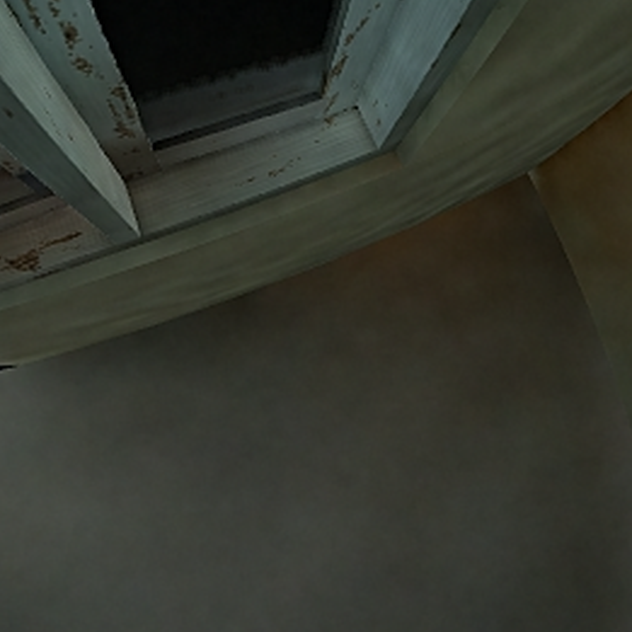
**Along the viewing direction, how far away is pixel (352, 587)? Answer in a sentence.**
Relative to the camera, pixel (352, 587) sits at a depth of 1.82 m.

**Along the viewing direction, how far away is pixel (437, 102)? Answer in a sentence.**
Relative to the camera, pixel (437, 102) sits at a depth of 0.69 m.

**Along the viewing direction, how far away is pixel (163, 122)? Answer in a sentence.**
Relative to the camera, pixel (163, 122) sits at a depth of 0.66 m.

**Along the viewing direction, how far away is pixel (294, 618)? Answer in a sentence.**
Relative to the camera, pixel (294, 618) sits at a depth of 1.79 m.

